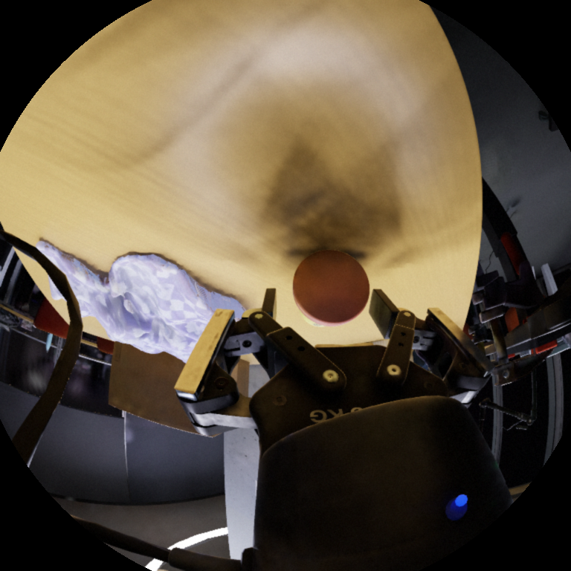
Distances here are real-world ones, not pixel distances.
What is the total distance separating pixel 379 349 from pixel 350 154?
0.09 meters

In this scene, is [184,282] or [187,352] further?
[187,352]

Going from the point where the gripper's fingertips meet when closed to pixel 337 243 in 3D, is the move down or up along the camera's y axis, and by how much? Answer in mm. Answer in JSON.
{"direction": "up", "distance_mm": 35}

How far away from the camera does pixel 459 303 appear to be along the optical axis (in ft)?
0.79

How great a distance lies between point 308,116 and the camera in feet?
0.21

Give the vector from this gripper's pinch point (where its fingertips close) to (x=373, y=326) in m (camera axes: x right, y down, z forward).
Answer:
(0.115, 0.060, 0.162)

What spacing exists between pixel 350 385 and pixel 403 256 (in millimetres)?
114

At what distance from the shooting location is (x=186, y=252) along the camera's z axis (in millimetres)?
148

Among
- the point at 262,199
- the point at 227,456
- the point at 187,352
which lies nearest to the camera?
the point at 262,199

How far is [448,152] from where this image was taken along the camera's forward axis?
0.07m

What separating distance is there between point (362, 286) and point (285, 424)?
0.10m

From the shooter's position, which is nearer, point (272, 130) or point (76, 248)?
point (272, 130)

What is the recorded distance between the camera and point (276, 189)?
0.10 meters

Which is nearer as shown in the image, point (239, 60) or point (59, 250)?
point (239, 60)

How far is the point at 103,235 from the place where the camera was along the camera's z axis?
12.2 centimetres

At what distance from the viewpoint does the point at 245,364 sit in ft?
2.82

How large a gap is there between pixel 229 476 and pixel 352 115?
4.876ft

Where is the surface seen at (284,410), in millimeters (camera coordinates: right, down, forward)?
(0, 43, 66)

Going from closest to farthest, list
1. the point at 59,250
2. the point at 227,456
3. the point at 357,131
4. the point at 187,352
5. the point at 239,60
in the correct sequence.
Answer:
the point at 239,60, the point at 357,131, the point at 59,250, the point at 187,352, the point at 227,456

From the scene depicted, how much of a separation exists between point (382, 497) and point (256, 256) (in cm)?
14.9

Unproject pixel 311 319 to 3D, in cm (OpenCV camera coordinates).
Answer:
(1.6, 2.1, 13.2)

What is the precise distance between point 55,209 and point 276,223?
16.8cm

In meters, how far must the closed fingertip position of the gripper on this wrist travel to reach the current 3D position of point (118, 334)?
0.21

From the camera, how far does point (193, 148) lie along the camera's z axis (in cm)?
7.4

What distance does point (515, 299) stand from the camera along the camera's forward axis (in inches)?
6.59

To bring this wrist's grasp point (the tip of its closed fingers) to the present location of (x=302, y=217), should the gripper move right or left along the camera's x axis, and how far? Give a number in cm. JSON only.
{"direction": "left", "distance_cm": 2.1}

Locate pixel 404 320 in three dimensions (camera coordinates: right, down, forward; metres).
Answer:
(0.069, 0.020, 0.111)
